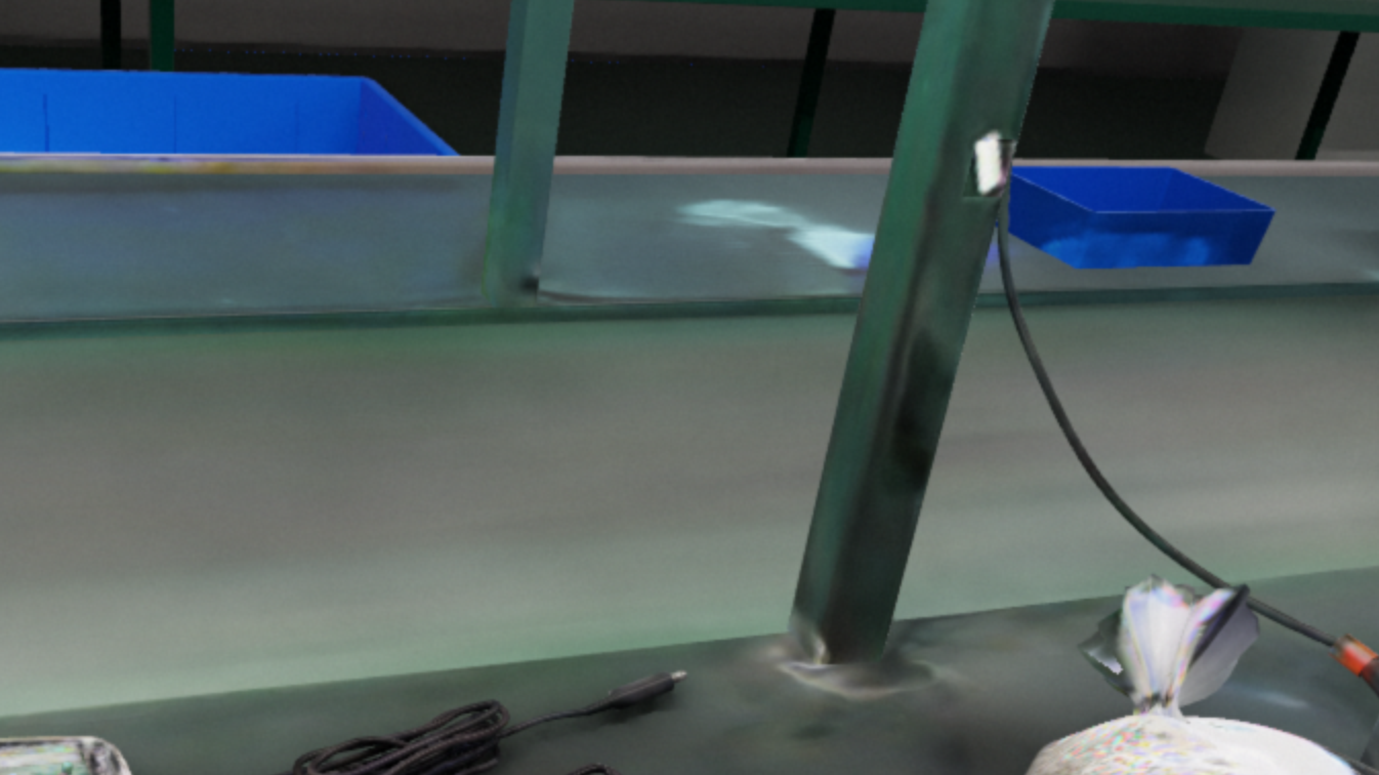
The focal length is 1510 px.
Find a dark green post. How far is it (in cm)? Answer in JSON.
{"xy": [892, 339], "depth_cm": 73.0}
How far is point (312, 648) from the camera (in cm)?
80.9
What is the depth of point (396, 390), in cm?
112.1
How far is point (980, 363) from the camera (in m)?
1.291
